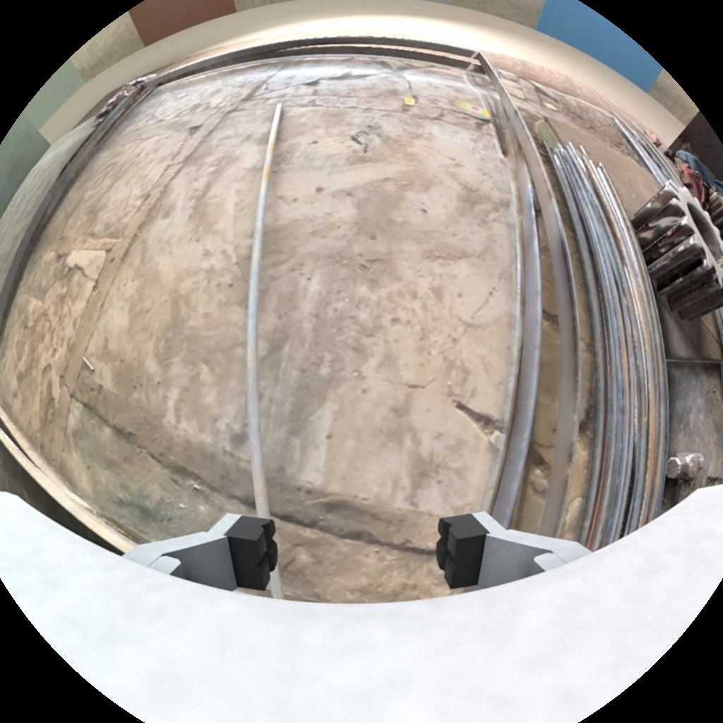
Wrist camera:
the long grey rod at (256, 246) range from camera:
293 millimeters
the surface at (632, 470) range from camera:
245 millimeters
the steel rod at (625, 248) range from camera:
290 millimeters
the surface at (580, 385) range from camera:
222 millimeters
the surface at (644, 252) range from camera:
308 millimeters
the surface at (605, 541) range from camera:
232 millimeters
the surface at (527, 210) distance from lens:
318 millimeters
